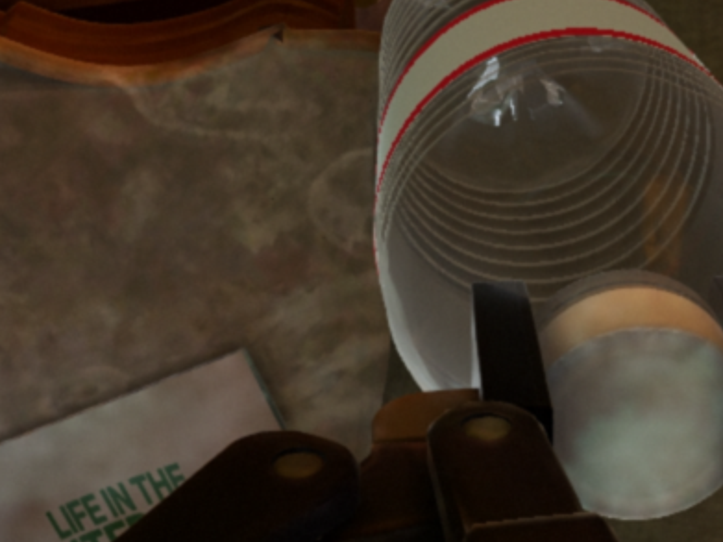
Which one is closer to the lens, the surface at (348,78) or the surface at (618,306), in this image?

surface at (618,306)

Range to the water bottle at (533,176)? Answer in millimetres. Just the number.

169

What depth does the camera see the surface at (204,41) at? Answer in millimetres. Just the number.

602

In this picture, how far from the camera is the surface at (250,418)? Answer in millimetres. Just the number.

575

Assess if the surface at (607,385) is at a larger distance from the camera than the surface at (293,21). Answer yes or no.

no

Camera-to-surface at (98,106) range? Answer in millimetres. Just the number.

526

